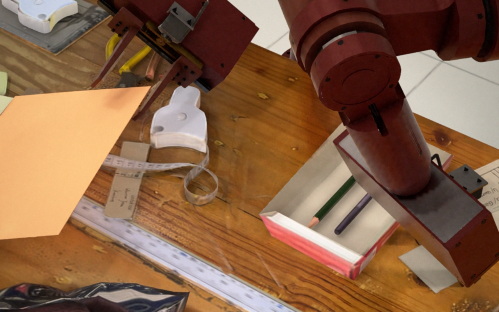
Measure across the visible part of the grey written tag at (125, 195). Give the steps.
True size ≈ 2.8 cm
Edges: (109, 191), (137, 198)
Size in the image = sqrt((137 - 109)^2 + (198 - 191)^2) = 29 px
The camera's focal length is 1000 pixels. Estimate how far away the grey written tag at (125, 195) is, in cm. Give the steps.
Depth = focal length * true size / size in the image = 1000 * 2.8 / 29 = 96.6 cm
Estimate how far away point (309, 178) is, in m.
0.956
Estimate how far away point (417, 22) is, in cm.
67.9
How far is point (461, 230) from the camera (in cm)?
73.1
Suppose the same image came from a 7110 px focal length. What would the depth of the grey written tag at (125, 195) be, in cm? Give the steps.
Depth = focal length * true size / size in the image = 7110 * 2.8 / 29 = 686.5 cm
